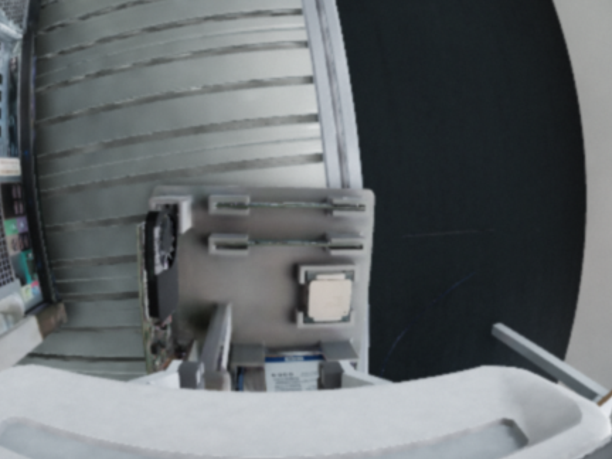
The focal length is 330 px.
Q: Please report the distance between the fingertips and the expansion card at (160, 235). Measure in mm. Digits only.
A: 144
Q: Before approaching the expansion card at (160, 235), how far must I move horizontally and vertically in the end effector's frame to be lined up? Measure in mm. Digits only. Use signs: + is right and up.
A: -80, 68
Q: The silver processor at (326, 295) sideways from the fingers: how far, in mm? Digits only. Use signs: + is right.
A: 62
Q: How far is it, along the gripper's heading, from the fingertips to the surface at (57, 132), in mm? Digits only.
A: 144
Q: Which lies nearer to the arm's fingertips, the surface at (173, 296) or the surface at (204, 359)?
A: surface at (204, 359)
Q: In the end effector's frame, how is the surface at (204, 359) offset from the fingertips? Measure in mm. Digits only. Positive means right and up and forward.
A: -40, -20, 67
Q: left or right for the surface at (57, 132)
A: left
